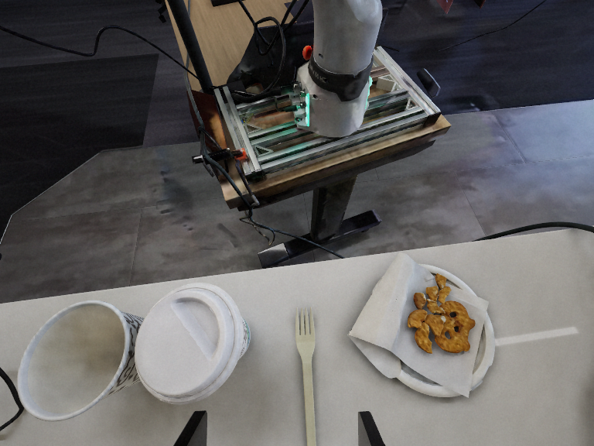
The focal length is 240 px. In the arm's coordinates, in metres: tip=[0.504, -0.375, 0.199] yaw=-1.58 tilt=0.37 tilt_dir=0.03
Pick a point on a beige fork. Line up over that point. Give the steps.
Beige fork: pixel (302, 341)
Where the gripper would land: (291, 376)
Gap right in the picture ≈ 0.014 m
Gap up in the picture ≈ 0.037 m
Picture right, in the arm's axes = (cos(yaw), sin(yaw)) = (cos(-1.58), sin(-1.58)) = (-0.009, -1.000)
Picture up, in the arm's axes = (-sin(yaw), cos(yaw)) = (1.000, -0.009)
Move = gap right × picture right + gap up × picture up = 0.014 × (-0.009, -1.000) + 0.037 × (1.000, -0.009) = (0.037, -0.014) m
New position = tip + move = (0.504, -0.375) + (0.037, -0.014) = (0.541, -0.389) m
Distance to move = √(0.037² + (-0.014)²) = 0.040 m
Lined up already (within 0.02 m)? 0.040 ≥ 0.02, so no
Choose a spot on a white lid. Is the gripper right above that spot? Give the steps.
White lid: pixel (186, 363)
Where the gripper would land: (291, 376)
Gap right in the picture ≈ -0.077 m
Gap up in the picture ≈ 0.023 m
Picture right, in the arm's axes = (cos(yaw), sin(yaw)) = (cos(-1.58), sin(-1.58)) = (-0.009, -1.000)
Picture up, in the arm's axes = (-sin(yaw), cos(yaw)) = (1.000, -0.009)
Move = gap right × picture right + gap up × picture up = -0.077 × (-0.009, -1.000) + 0.023 × (1.000, -0.009) = (0.024, 0.077) m
New position = tip + move = (0.504, -0.375) + (0.024, 0.077) = (0.528, -0.298) m
Distance to move = √(0.024² + 0.077²) = 0.081 m
Lined up (within 0.02 m)? 0.081 ≥ 0.02, so no
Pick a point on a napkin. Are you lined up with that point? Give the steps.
Napkin: pixel (371, 327)
Where the gripper would land: (291, 376)
Gap right in the picture ≈ 0.093 m
Gap up in the picture ≈ 0.053 m
Picture right, in the arm's axes = (cos(yaw), sin(yaw)) = (cos(-1.58), sin(-1.58)) = (-0.009, -1.000)
Picture up, in the arm's axes = (-sin(yaw), cos(yaw)) = (1.000, -0.009)
Move = gap right × picture right + gap up × picture up = 0.093 × (-0.009, -1.000) + 0.053 × (1.000, -0.009) = (0.052, -0.093) m
New position = tip + move = (0.504, -0.375) + (0.052, -0.093) = (0.556, -0.468) m
Distance to move = √(0.052² + (-0.093)²) = 0.107 m
Lined up (within 0.02 m)? 0.107 ≥ 0.02, so no
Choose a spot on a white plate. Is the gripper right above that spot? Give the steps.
White plate: pixel (486, 345)
Where the gripper would land: (291, 376)
Gap right in the picture ≈ 0.234 m
Gap up in the picture ≈ 0.034 m
Picture right, in the arm's axes = (cos(yaw), sin(yaw)) = (cos(-1.58), sin(-1.58)) = (-0.009, -1.000)
Picture up, in the arm's axes = (-sin(yaw), cos(yaw)) = (1.000, -0.009)
Move = gap right × picture right + gap up × picture up = 0.234 × (-0.009, -1.000) + 0.034 × (1.000, -0.009) = (0.032, -0.234) m
New position = tip + move = (0.504, -0.375) + (0.032, -0.234) = (0.536, -0.609) m
Distance to move = √(0.032² + (-0.234)²) = 0.236 m
Lined up (within 0.02 m)? 0.236 ≥ 0.02, so no
